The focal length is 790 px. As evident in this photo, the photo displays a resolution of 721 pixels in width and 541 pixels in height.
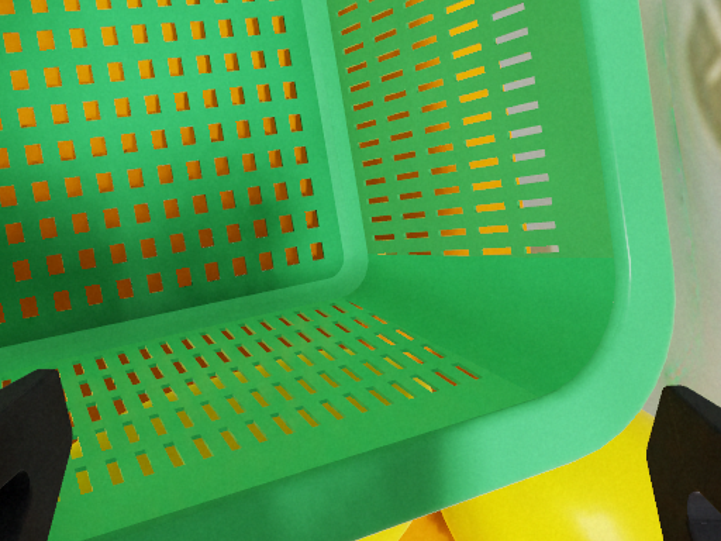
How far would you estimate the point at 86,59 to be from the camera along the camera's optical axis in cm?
22.5

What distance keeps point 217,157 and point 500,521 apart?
0.137m

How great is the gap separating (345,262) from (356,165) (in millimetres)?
32

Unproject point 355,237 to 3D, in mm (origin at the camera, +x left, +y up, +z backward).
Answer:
(2, 11, -259)

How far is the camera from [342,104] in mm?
253

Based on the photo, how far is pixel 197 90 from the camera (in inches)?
9.42

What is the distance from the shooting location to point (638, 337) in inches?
7.28

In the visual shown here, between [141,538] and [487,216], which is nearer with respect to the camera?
[141,538]

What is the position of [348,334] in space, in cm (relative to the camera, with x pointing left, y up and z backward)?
(0.3, -1.8, -22.2)

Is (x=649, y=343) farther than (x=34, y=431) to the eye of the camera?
Yes

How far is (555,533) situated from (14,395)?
0.552 feet

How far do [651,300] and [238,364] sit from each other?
4.07 inches

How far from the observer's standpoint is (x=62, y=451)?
0.117m

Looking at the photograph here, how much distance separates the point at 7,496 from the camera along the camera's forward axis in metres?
0.105

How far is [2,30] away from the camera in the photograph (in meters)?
0.215

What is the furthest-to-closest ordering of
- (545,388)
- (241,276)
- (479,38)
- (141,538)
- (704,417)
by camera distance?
(241,276) > (479,38) > (545,388) > (141,538) > (704,417)

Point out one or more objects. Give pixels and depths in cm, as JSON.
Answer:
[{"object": "green plastic basket", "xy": [609, 320], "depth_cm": 18.5}]

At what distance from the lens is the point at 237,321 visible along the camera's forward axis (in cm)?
23.9
